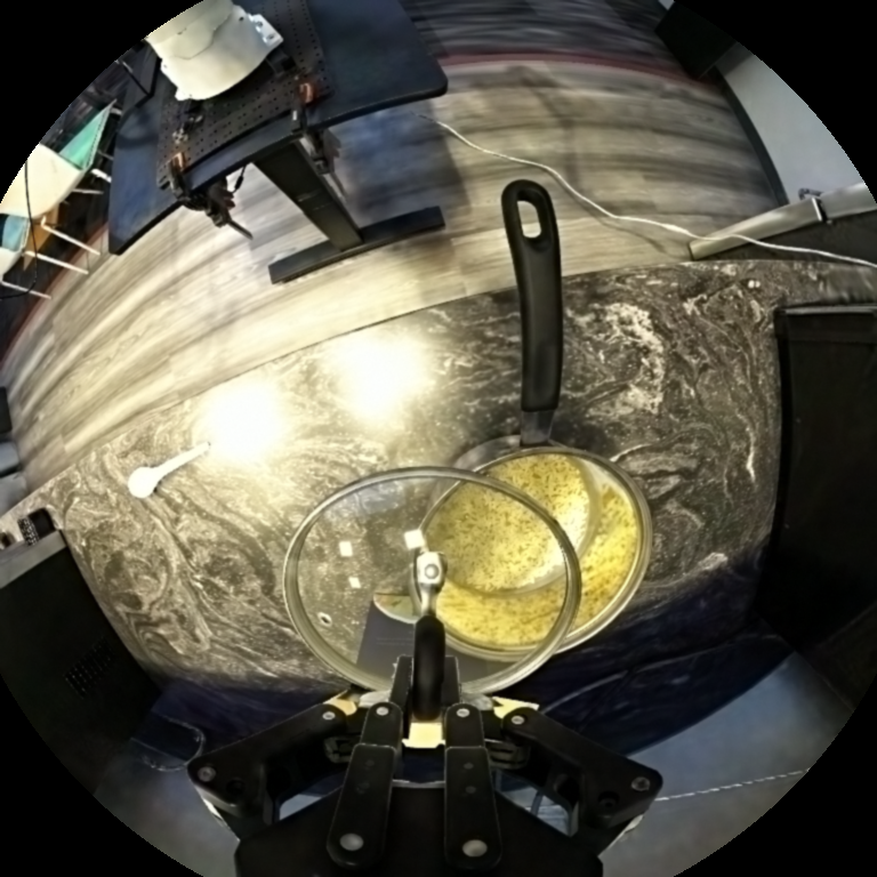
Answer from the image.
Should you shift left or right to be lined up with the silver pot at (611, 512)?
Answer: right
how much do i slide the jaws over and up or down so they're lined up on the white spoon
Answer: left 35.2 centimetres, up 6.3 centimetres
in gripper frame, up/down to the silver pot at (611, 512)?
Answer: up 5.3 centimetres
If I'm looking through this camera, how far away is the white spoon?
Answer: 30.0 centimetres
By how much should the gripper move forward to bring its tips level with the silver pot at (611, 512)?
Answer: 12.1 centimetres
